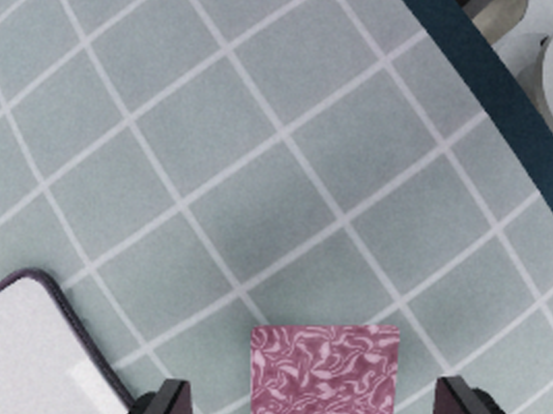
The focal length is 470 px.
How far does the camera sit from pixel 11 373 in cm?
18.1

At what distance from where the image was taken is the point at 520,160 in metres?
0.168

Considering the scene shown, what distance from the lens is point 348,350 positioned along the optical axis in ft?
0.574

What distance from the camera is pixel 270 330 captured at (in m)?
0.174

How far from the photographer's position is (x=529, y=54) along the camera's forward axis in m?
0.644
